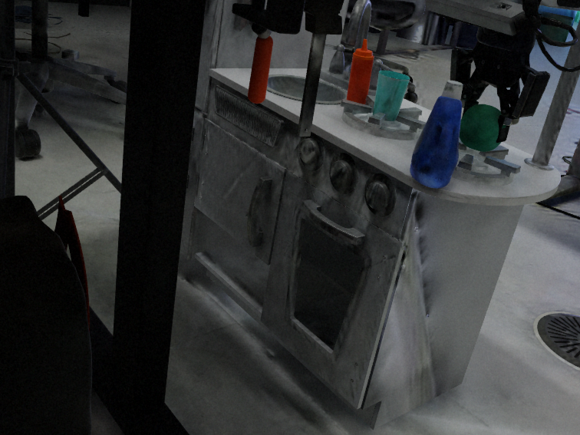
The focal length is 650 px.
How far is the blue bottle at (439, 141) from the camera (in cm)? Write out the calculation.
Actual span ≈ 11.0 cm
Opposite edges: (425, 185), (454, 99)
Span in the image = √((454 − 425)² + (185 − 99)²) = 91 px
Distance from the camera = focal length × actual span ÷ span in the image = 650 × 11.0 ÷ 91 = 78.6 cm
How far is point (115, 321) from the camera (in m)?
0.92
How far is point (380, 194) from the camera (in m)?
0.87
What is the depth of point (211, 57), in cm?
113.0
